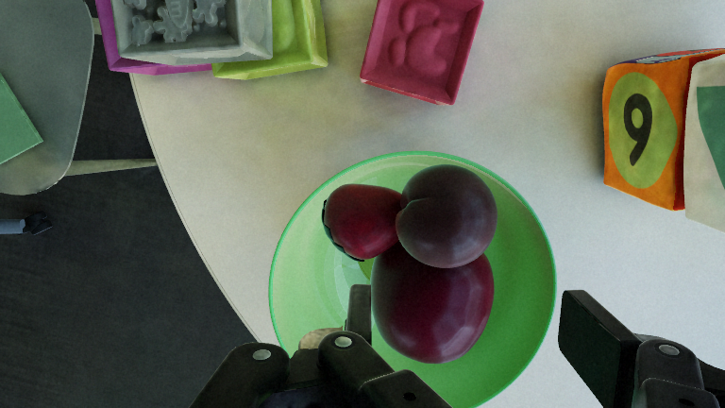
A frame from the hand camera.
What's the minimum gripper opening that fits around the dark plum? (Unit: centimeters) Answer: 5.0 cm
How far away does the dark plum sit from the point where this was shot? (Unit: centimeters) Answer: 22.6 cm
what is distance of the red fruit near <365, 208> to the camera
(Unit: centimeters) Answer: 26.1 cm
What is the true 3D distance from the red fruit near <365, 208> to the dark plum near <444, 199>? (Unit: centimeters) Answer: 5.1 cm
